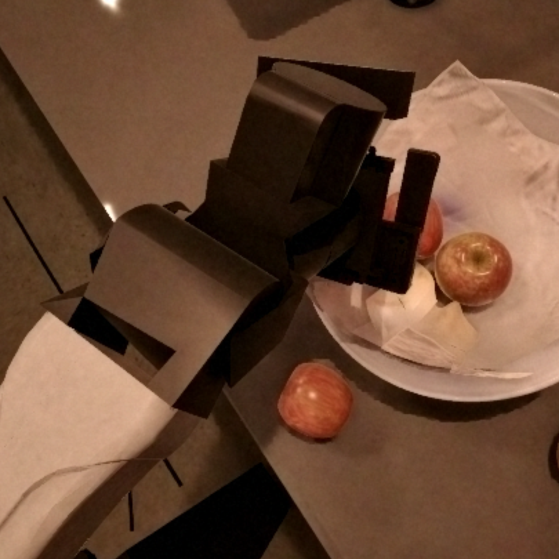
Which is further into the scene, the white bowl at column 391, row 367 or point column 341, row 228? the white bowl at column 391, row 367
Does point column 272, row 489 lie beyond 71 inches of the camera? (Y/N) N
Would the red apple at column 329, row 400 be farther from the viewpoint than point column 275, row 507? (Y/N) N
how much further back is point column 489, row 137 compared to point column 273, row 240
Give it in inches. approximately 11.4 inches
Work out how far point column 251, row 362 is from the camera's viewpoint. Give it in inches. approximately 8.1 inches
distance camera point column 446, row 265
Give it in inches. approximately 19.7 inches
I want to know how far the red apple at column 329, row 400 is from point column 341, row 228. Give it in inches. approximately 10.3 inches
